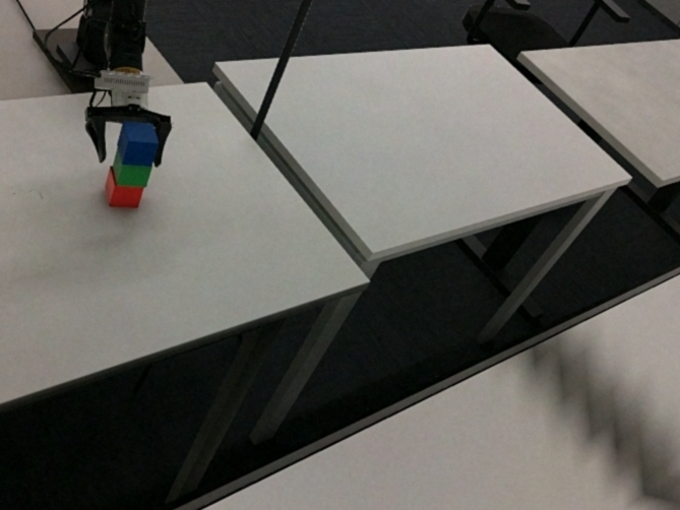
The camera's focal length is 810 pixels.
Where along the depth axis is the green cube at pixel column 133, row 180, counting from the camera? [centimeters]
Answer: 136 centimetres.
How far is the blue cube at pixel column 137, row 139 from where the picture was taken? [centimeters]
Answer: 130 centimetres.
Range to point column 523, row 216? [centimeters]
Answer: 198 centimetres.
Range to point column 349, row 416? [centimeters]
Answer: 223 centimetres.
Measure how far point column 83, row 327 and the blue cube at pixel column 137, row 139 are from each other. [centimeters]
Answer: 32 centimetres.
